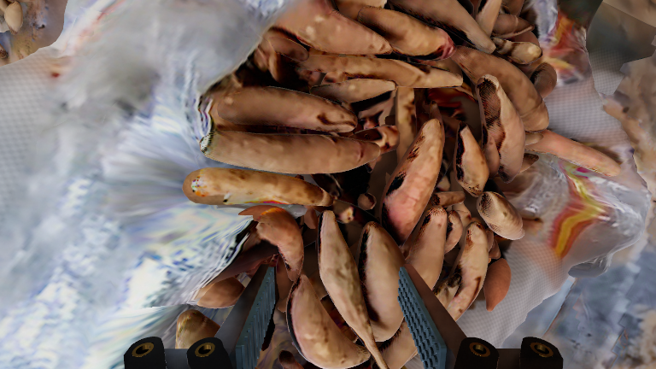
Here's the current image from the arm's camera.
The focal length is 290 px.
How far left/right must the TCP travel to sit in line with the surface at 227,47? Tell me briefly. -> Best guess: 5.9 cm to the left.
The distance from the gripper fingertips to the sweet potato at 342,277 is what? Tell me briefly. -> Estimated at 1.6 cm.
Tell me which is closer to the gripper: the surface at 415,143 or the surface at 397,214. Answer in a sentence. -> I'd say the surface at 397,214.
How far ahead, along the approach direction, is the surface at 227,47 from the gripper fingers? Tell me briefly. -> Around 1.1 cm forward.
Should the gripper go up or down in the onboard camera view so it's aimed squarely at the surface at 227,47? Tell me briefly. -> Up from the camera's view.
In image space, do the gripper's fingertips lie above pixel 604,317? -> Yes.
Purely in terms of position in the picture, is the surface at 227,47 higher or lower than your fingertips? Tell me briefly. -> The surface at 227,47 is higher in the picture.
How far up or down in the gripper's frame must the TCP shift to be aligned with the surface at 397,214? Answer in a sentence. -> Go 2.3 cm up.
